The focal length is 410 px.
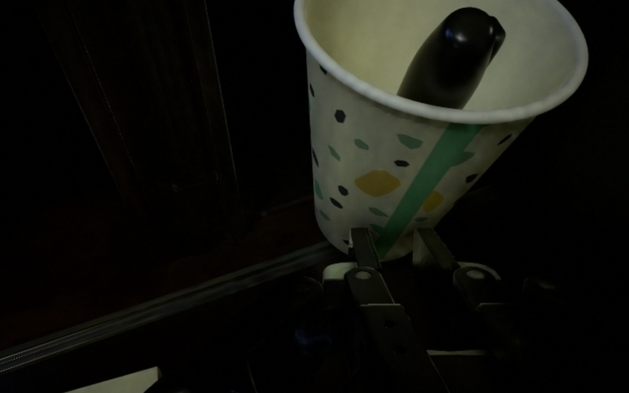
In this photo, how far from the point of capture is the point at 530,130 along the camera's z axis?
0.653 ft

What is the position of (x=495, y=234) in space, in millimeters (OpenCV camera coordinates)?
(93, 20, 213)

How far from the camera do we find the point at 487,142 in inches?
4.61

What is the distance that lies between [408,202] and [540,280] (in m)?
0.05

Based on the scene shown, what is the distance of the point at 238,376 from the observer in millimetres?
85

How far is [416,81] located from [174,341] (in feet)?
0.46

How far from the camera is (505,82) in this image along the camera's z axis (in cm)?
15.7

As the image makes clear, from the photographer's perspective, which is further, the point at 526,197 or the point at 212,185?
the point at 526,197

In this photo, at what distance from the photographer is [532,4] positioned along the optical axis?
0.14 metres

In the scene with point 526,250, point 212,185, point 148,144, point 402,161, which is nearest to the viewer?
point 402,161

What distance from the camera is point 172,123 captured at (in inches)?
5.68

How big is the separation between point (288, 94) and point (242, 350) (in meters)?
0.23

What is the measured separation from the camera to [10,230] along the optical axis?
0.21 metres

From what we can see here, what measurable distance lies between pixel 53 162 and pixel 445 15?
23.1cm

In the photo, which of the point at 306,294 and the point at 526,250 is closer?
the point at 306,294

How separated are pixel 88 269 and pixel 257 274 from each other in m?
0.08

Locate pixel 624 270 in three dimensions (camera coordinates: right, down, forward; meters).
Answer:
(0.114, 0.027, 0.152)

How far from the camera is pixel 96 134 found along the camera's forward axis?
5.42 inches

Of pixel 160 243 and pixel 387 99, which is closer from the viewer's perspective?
pixel 387 99

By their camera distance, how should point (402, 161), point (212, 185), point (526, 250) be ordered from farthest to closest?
point (526, 250)
point (212, 185)
point (402, 161)

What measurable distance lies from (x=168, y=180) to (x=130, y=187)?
0.047 ft

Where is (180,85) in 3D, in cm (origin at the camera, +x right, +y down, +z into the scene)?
(-4.5, -3.7, 13.7)

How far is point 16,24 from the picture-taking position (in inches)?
12.14
